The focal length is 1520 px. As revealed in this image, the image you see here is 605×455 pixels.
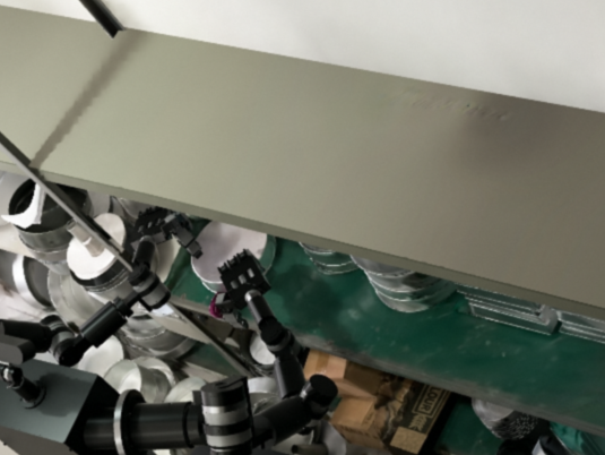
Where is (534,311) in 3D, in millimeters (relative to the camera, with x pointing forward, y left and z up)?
(3641, -555, -202)

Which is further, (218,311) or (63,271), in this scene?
(63,271)

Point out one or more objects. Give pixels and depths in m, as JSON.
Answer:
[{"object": "round pan", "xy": [404, 281], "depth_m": 3.777}]

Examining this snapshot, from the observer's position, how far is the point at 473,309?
3.80 meters

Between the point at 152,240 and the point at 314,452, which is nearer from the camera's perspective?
the point at 152,240

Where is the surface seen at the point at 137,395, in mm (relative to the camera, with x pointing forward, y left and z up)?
(3332, 363, -369)

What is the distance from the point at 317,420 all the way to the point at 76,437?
57.4cm

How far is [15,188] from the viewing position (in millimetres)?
4632

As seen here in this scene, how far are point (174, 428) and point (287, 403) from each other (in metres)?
0.30

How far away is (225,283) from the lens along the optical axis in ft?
12.88

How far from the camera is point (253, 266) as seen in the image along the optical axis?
3912 mm

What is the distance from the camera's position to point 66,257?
4387 mm

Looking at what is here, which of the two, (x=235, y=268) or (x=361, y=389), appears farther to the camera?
(x=361, y=389)

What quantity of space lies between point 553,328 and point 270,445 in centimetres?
79.3

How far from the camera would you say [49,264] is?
4429mm

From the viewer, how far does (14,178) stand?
4623 mm

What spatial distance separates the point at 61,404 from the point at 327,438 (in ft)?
4.64

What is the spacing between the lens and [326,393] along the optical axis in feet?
11.43
